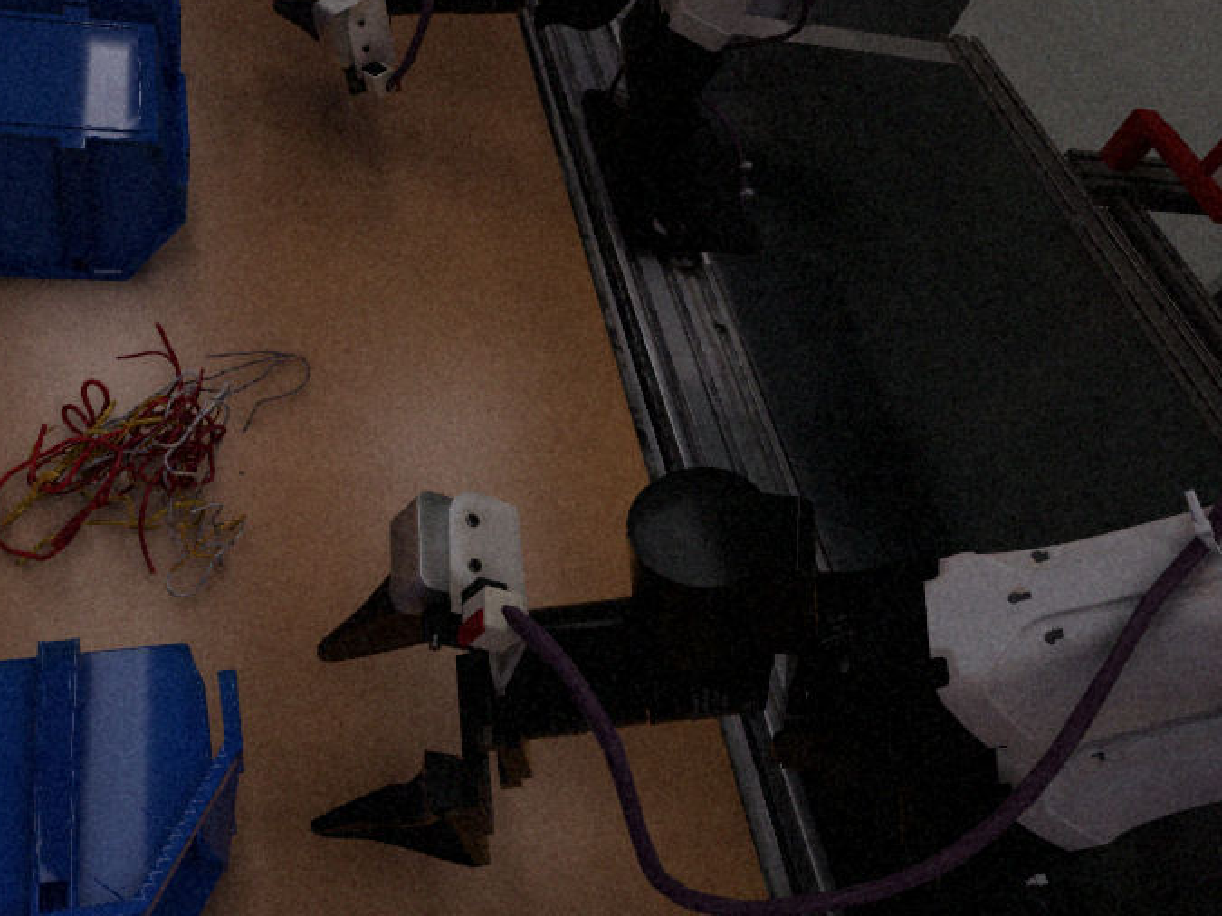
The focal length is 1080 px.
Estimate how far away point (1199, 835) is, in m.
0.70
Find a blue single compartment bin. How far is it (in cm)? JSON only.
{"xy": [46, 875], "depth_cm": 37.8}
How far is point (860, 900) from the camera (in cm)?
36.5
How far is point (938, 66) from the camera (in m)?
1.26
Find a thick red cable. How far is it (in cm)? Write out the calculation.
Position in the image: (66, 538)
Opposite edges: (7, 553), (95, 438)
Size in the image = √((95 − 7)² + (553 − 438)²) = 145 px
True size ≈ 8.2 cm
Distance from the camera = focal length × true size / size in the image = 1080 × 8.2 / 145 = 61.1 cm
